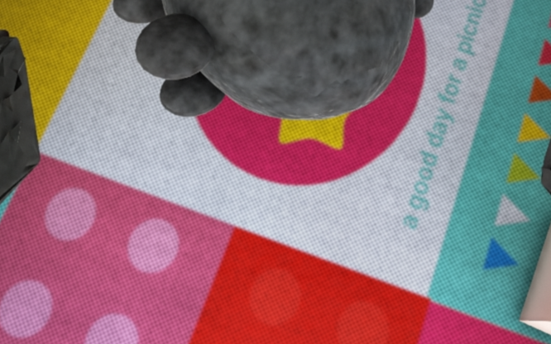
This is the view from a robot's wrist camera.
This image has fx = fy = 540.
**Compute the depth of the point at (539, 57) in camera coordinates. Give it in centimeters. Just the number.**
27.7

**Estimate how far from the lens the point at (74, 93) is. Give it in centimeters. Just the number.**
27.0

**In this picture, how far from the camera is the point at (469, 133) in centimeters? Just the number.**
26.6

